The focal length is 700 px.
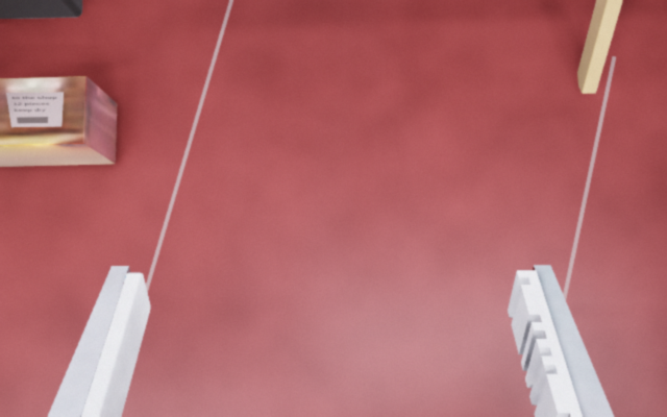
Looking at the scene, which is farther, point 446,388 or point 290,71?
point 290,71

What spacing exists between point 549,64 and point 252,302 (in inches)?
22.89

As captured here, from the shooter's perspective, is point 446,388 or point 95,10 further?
point 95,10

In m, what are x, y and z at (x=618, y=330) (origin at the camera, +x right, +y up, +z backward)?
(0.414, -0.178, -1.022)

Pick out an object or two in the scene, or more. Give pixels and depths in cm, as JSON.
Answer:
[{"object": "carton", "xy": [57, 127], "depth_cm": 95.3}]

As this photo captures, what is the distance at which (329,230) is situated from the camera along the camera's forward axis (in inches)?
41.51

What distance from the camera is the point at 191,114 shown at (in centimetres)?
108.7

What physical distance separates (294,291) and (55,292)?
1.169 ft

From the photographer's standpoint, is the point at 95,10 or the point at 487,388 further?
the point at 95,10

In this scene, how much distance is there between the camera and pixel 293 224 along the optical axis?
41.62 inches

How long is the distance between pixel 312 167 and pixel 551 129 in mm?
369

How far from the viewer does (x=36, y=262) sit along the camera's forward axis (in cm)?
105.8

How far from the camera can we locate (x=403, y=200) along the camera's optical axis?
1059 mm

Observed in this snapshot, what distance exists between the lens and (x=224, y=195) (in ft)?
3.499

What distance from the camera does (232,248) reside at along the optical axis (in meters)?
1.054

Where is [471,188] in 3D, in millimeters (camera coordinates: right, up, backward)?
(208, 31, -1059)

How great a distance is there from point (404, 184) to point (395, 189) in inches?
0.64

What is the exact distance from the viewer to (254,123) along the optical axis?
108.3cm
